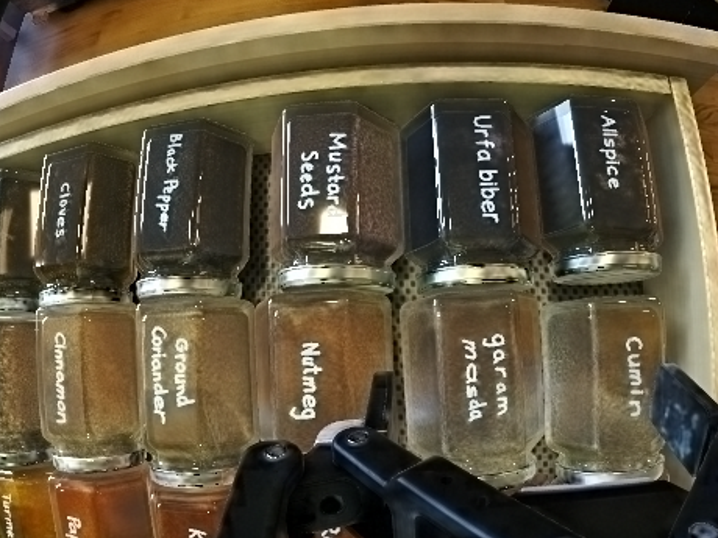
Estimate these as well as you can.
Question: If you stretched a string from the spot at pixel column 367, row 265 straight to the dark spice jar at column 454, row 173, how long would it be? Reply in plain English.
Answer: I get 6.3 cm.

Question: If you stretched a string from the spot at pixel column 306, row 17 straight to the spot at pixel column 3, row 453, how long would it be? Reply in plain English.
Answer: I get 31.5 cm.

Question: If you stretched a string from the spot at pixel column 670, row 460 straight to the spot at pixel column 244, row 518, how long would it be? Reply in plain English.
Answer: I get 26.8 cm.

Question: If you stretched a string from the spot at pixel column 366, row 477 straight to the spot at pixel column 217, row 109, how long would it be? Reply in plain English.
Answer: I get 23.2 cm.

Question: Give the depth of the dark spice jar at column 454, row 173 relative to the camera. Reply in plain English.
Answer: Maybe 24.4 cm.

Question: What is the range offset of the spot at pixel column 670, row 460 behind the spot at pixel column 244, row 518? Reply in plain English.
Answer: It's 15.7 cm deeper.

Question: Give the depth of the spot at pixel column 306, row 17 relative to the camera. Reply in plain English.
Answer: It's 22.7 cm away.

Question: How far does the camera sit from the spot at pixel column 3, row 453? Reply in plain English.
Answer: That's 25.9 cm.

